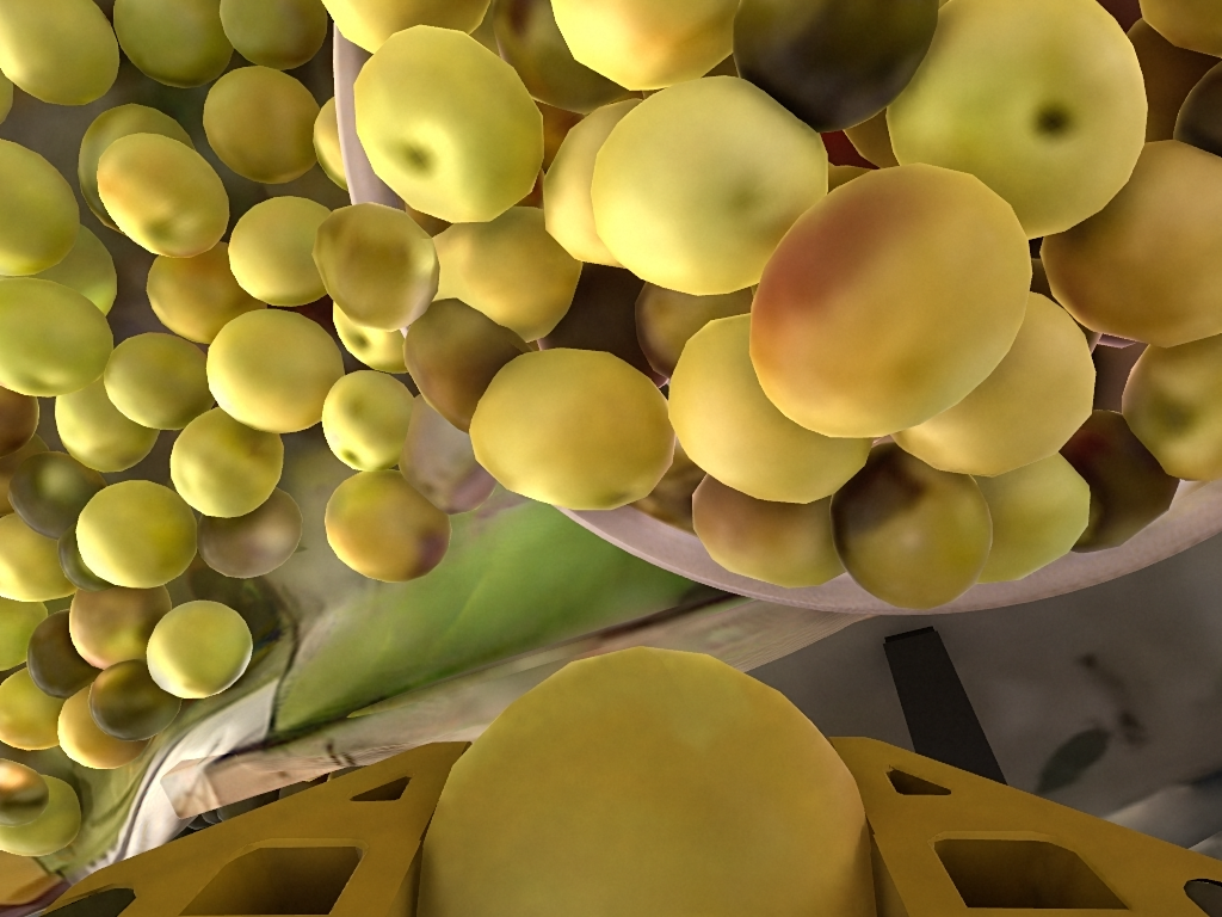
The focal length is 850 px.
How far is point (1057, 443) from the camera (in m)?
0.160
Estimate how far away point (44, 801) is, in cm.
34.1
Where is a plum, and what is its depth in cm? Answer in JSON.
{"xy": [723, 140], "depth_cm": 13.8}
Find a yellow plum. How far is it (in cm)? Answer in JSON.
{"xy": [408, 536], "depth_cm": 28.7}
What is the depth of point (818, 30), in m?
0.131
